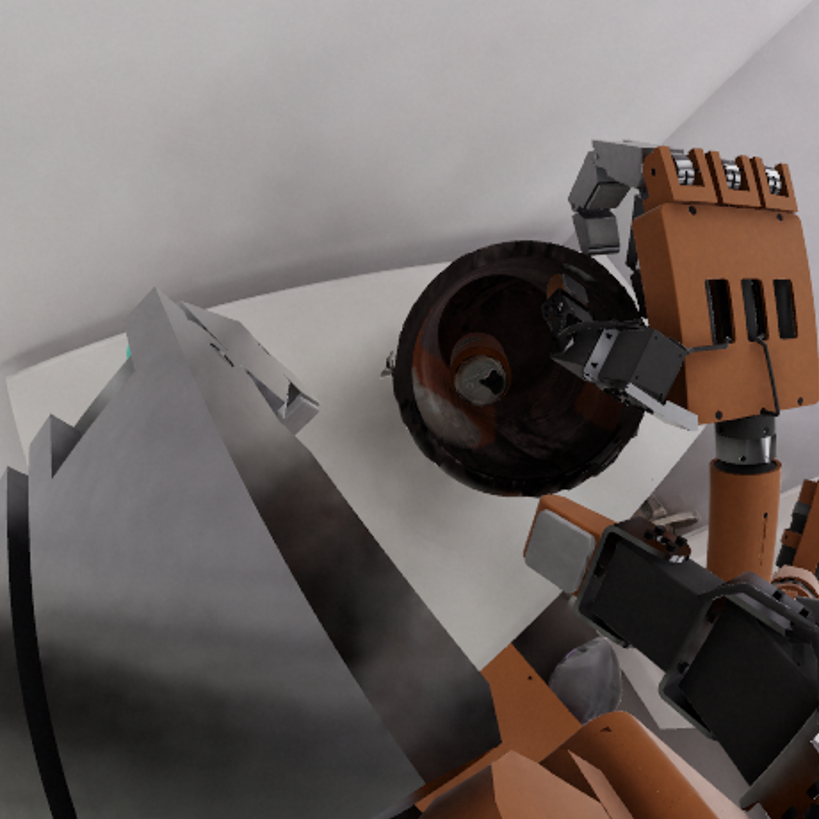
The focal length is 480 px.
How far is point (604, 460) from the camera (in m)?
0.36
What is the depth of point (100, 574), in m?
0.04
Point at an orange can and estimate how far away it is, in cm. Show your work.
Location: (488, 362)
Opposite edges: (450, 369), (510, 369)
Size in the image = 510 - 450 = 60 px
Physical size ≈ 6.2 cm
Distance = focal length * physical size / size in the image = 480 * 6.2 / 60 = 49.6 cm
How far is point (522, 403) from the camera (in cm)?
53.4
